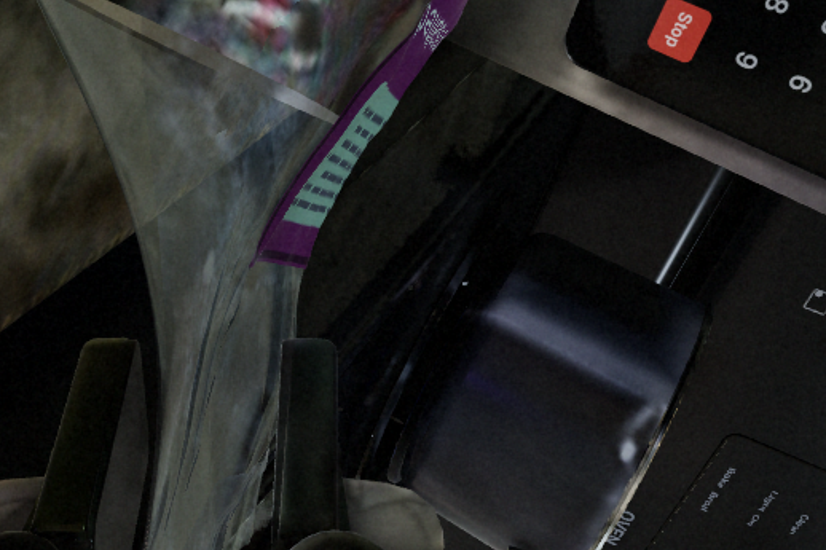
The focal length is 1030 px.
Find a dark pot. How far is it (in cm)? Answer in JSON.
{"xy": [563, 321], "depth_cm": 44.0}
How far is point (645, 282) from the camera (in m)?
0.471
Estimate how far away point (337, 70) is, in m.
0.131
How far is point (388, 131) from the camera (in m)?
0.407
